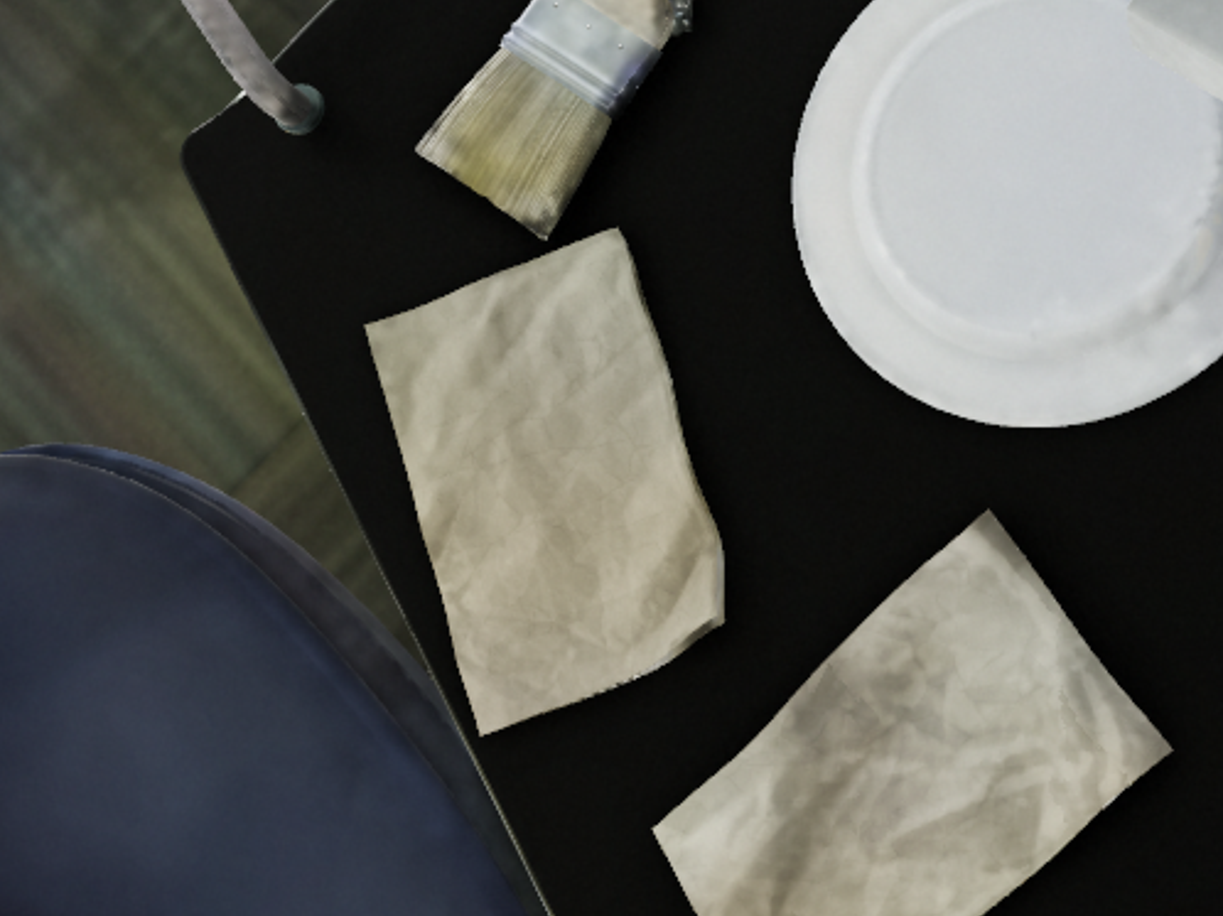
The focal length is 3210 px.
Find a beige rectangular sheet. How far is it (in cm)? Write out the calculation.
Pixel: (966, 669)
Edges: (807, 680), (996, 901)
Size in the image = √((996 − 807)² + (901 − 680)²) = 291 px
True size ≈ 10.3 cm
Depth = focal length × true size ÷ size in the image = 3210 × 10.3 ÷ 291 = 113.6 cm
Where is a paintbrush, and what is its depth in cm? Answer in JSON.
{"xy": [629, 3], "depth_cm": 119.4}
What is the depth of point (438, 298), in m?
1.202
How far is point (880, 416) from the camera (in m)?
1.150
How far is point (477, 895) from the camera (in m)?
1.368
